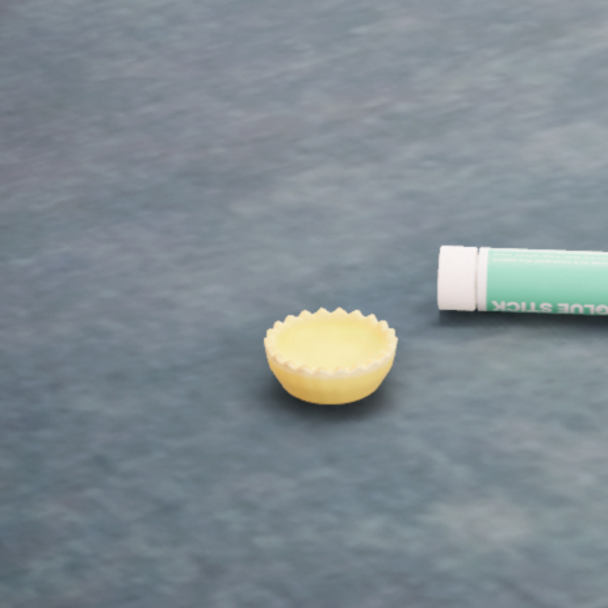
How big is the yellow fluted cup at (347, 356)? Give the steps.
Physical size ≈ 4.5 cm
Endpoints: (266, 356), (393, 356)
Apparent size = 393 - 266 = 127 px
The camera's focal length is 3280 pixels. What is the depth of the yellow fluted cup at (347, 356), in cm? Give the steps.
Depth = focal length · physical size / apparent size = 3280 · 4.5 / 127 = 116.2 cm
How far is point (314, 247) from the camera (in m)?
1.279
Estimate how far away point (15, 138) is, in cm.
136.6
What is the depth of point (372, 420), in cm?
115.7
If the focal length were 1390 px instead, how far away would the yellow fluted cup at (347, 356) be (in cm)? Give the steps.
Depth = focal length · physical size / apparent size = 1390 · 4.5 / 127 = 49.3 cm
